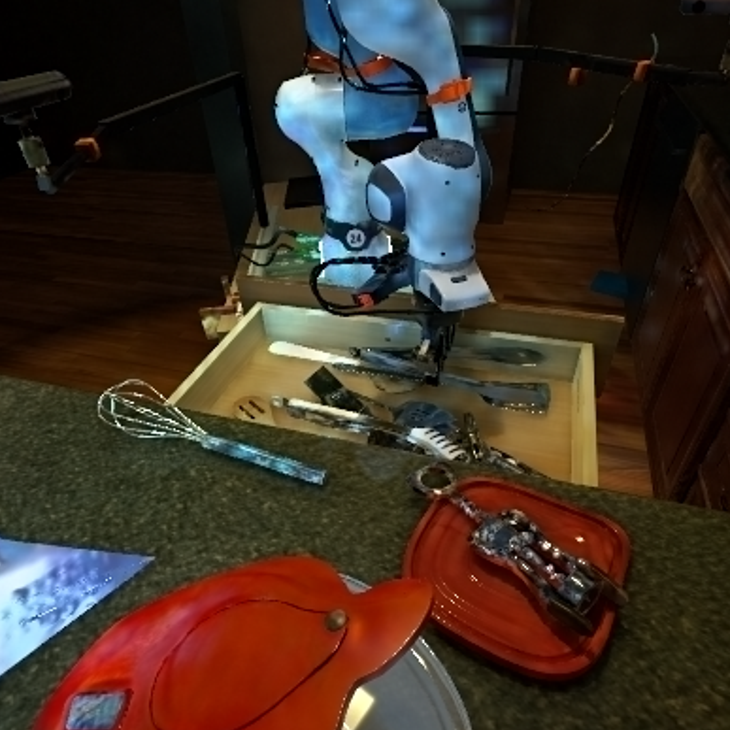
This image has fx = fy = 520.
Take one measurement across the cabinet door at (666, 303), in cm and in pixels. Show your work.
Real span ≈ 59.4 cm
Endpoints: (637, 391), (695, 216)
Span in pixels = sqrt((695 - 637)^2 + (391 - 216)^2) = 184 px
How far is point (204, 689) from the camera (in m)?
0.272
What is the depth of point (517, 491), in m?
0.474
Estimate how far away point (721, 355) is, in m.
1.152
